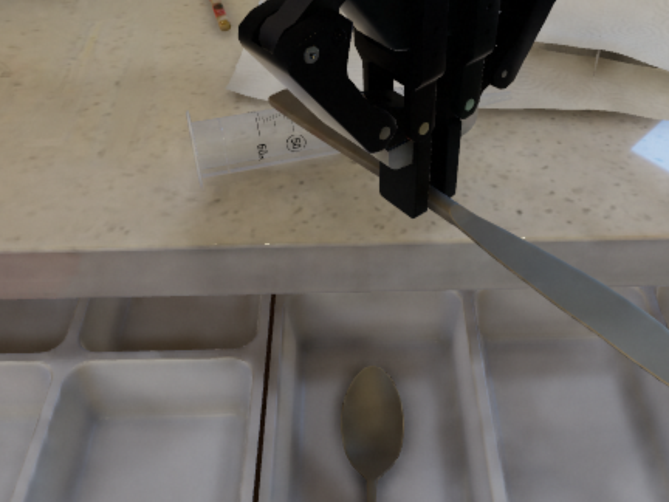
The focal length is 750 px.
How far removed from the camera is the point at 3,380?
0.469m

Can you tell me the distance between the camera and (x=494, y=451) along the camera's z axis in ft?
1.331

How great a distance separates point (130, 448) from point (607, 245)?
0.305 meters

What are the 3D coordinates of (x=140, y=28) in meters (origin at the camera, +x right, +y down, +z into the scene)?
(-0.132, -0.151, 0.507)

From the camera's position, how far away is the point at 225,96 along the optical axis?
1.468ft

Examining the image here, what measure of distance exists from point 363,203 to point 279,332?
0.128 metres

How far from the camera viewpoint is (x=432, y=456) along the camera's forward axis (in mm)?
457

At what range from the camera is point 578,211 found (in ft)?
1.205

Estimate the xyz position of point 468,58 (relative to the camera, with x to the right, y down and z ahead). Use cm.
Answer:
(4.5, -6.5, 25.0)

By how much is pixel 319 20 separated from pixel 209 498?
12.65 inches

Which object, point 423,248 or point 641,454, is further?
point 641,454

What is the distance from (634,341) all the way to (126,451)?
13.12 inches

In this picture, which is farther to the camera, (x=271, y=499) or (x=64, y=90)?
(x=64, y=90)

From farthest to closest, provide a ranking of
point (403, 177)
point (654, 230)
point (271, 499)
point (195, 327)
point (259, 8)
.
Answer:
point (195, 327) > point (271, 499) > point (654, 230) > point (403, 177) > point (259, 8)

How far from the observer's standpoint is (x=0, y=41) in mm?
502

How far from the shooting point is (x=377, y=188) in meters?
0.385

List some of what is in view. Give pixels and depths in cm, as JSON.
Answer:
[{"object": "silver knife", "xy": [614, 324], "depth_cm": 24.3}, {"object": "spoon", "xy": [381, 442], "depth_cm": 46.4}]

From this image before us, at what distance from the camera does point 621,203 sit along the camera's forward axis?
37.0 cm
